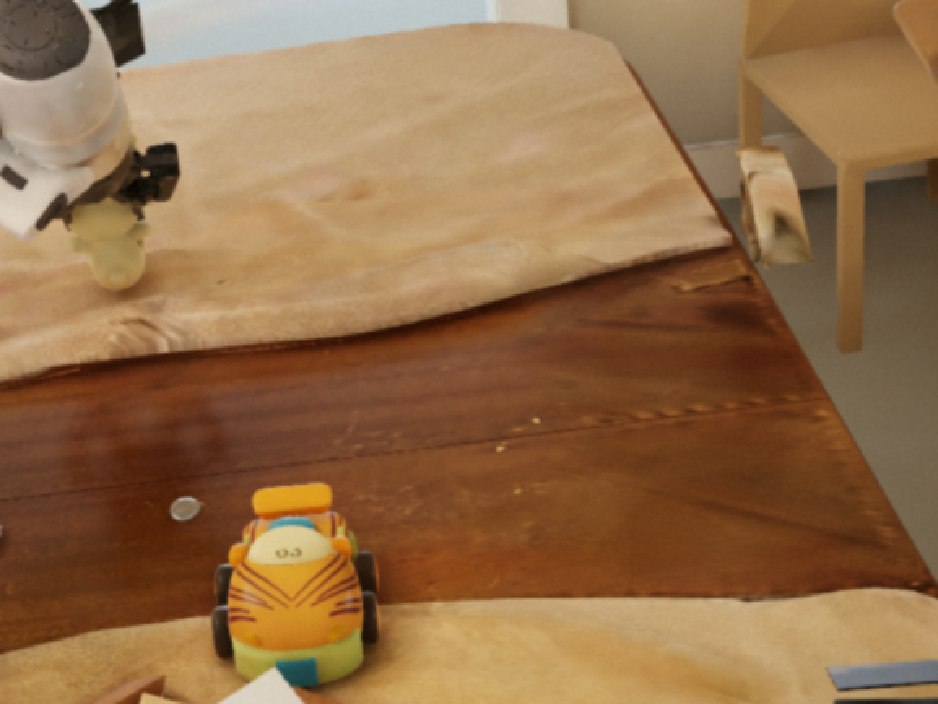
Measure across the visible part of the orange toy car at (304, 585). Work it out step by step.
True size ≈ 9.9 cm
Edges: (214, 585), (378, 585)
Size in the image = 378 - 214 = 164 px
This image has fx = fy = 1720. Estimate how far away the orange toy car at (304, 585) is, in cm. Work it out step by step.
Distance = focal length * true size / size in the image = 1720 * 9.9 / 164 = 103.8 cm
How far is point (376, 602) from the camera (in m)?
1.006
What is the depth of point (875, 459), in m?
2.304
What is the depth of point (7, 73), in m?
1.083
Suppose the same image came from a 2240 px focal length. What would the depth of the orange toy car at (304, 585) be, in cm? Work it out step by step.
Distance = focal length * true size / size in the image = 2240 * 9.9 / 164 = 135.2 cm
